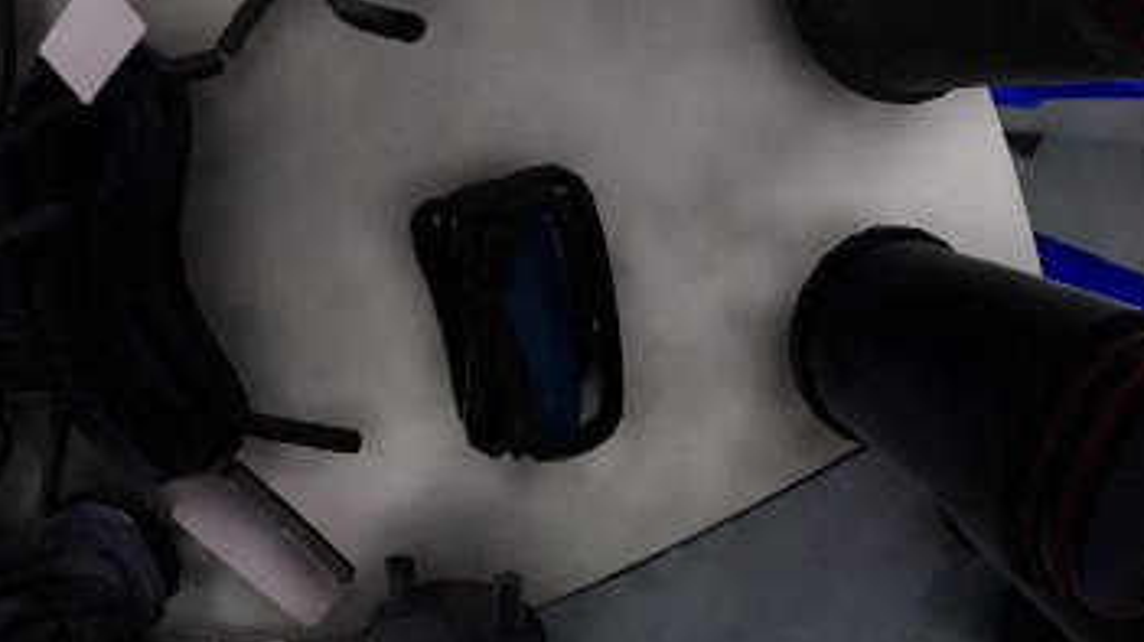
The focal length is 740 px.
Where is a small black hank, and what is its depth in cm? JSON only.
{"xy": [470, 242], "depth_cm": 11.8}
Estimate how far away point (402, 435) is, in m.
0.151
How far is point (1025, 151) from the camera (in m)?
0.794
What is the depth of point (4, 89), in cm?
12.4
